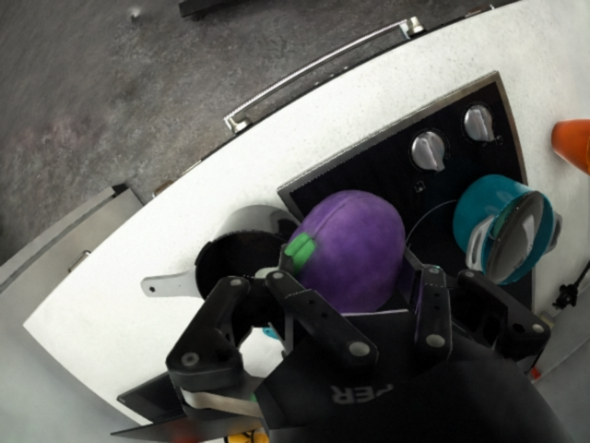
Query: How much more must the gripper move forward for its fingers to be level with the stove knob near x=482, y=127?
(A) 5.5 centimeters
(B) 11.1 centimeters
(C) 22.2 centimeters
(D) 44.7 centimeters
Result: (B)
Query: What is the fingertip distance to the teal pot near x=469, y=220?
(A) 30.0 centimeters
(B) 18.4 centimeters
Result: (B)
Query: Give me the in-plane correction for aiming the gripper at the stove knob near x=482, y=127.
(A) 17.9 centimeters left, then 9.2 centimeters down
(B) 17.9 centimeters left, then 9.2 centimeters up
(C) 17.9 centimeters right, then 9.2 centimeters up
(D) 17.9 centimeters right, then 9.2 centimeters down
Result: (C)
